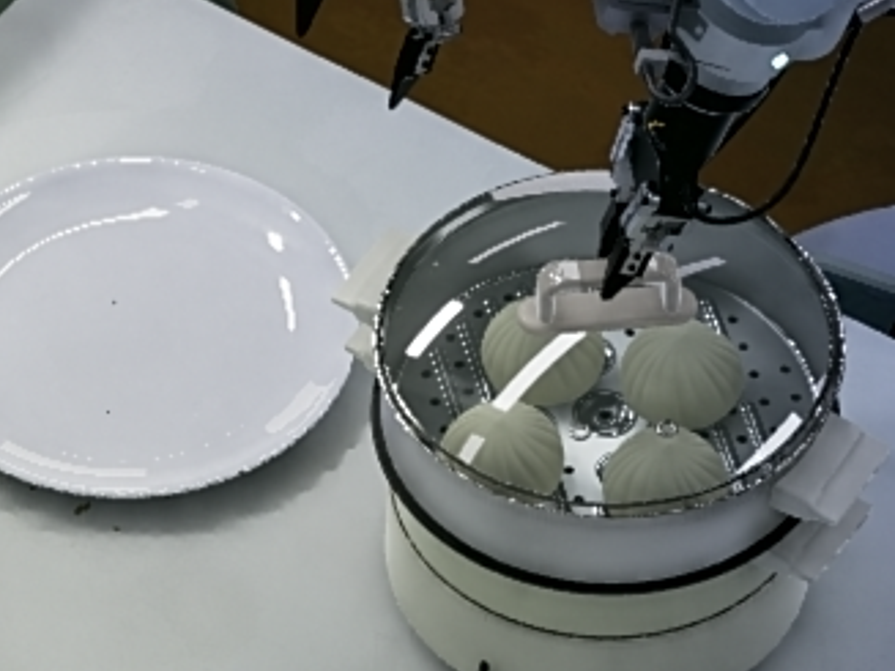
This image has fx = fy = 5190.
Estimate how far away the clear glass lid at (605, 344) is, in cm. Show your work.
Real size: about 28.4 cm
Endpoints: (392, 278), (818, 410)
Size in pixels = sqrt((818 - 392)^2 + (410 - 278)^2) = 446 px
Depth = focal length * real size / size in pixels = 5190 * 28.4 / 446 = 330.5 cm
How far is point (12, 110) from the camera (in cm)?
373.2
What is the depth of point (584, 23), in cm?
481.1
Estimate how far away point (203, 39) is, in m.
3.768
